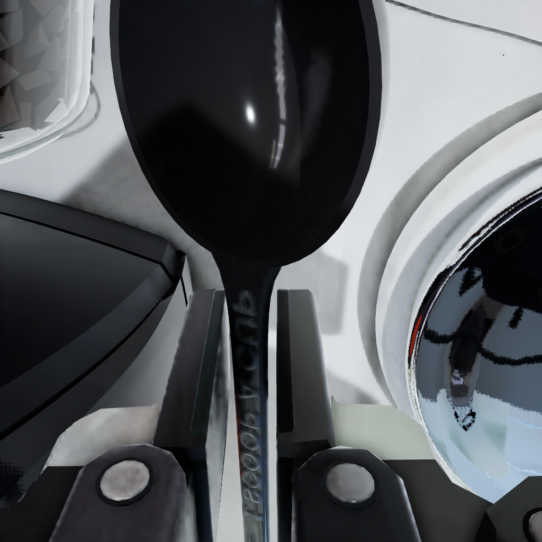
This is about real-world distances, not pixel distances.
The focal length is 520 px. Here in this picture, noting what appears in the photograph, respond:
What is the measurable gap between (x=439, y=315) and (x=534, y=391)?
0.032 metres

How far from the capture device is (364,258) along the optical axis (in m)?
0.174

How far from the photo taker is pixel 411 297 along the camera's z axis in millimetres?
156

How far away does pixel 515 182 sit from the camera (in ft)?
0.423

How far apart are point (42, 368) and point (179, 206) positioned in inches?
2.62

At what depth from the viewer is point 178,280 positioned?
0.590ft

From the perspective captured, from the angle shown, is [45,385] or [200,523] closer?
[200,523]

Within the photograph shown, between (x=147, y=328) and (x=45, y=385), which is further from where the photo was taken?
(x=147, y=328)

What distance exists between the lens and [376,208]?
165mm

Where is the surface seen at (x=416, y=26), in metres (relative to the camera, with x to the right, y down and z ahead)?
(0.038, -0.065, 0.139)

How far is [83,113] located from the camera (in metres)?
0.127

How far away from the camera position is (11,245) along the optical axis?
16.8 centimetres

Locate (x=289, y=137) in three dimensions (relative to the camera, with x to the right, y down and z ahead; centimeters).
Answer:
(0.3, -2.2, 8.8)

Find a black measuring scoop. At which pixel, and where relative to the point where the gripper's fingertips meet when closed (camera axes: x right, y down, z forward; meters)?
[244, 158], offset (-0.001, -0.031, -0.010)

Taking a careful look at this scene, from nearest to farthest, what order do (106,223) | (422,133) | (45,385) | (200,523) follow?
(200,523) → (45,385) → (422,133) → (106,223)

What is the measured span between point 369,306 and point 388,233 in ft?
0.093

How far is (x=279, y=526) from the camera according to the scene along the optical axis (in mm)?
68
